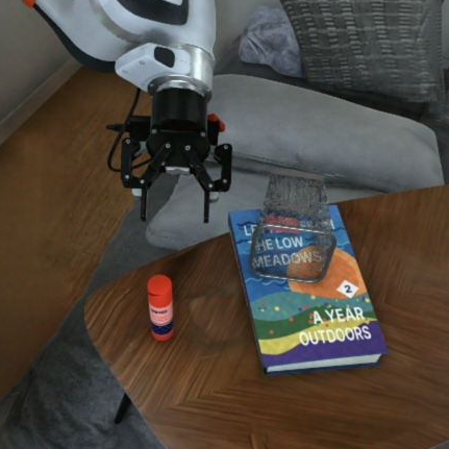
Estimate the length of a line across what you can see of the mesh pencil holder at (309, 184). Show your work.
Real size ≈ 14.7 cm
Opposite edges: (288, 280), (303, 172)
Size in the image = √((303 − 288)² + (280 − 172)²) = 109 px
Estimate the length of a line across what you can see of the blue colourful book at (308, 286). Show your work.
Real size ≈ 16.4 cm
Opposite edges: (246, 302), (361, 274)
Size in the image = √((361 − 246)² + (302 − 274)²) = 118 px
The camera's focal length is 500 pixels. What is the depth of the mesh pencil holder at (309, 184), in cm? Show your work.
Depth = focal length × real size ÷ size in the image = 500 × 14.7 ÷ 109 = 67.4 cm
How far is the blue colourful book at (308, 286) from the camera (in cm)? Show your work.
Depth = focal length × real size ÷ size in the image = 500 × 16.4 ÷ 118 = 69.5 cm
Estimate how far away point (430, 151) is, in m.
1.417
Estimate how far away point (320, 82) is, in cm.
185.4
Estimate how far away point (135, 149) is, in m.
0.638
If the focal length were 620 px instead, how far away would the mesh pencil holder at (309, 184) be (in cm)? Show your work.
Depth = focal length × real size ÷ size in the image = 620 × 14.7 ÷ 109 = 83.6 cm
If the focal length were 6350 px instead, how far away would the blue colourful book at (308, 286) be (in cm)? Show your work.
Depth = focal length × real size ÷ size in the image = 6350 × 16.4 ÷ 118 = 882.5 cm
